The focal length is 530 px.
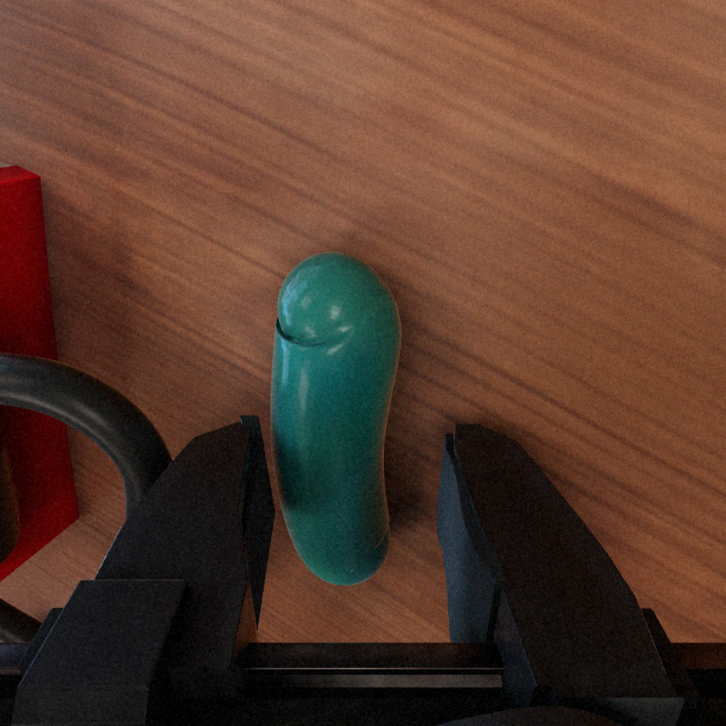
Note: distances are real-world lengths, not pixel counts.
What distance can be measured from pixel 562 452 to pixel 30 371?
88 mm

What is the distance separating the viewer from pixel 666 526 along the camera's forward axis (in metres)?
0.094

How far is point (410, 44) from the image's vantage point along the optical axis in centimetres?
7.6

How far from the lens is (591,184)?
2.95 inches

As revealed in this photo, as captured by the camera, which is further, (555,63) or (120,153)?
(120,153)

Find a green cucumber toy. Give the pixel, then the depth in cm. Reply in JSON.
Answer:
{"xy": [350, 531], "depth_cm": 10.1}

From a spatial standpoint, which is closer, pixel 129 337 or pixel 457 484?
pixel 457 484

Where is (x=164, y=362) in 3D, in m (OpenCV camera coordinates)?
(-0.048, 0.000, 0.128)

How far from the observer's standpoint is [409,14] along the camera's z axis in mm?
75

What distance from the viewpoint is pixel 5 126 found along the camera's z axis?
115 mm

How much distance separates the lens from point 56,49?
10.1cm

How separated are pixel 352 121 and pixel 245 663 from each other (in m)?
0.077

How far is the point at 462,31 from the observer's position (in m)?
0.073

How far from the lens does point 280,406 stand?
3.49 inches

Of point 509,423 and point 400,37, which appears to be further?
point 509,423

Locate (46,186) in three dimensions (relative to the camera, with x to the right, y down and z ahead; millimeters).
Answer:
(-70, -39, 118)

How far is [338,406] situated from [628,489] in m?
0.053

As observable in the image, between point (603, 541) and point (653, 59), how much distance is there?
8.0cm
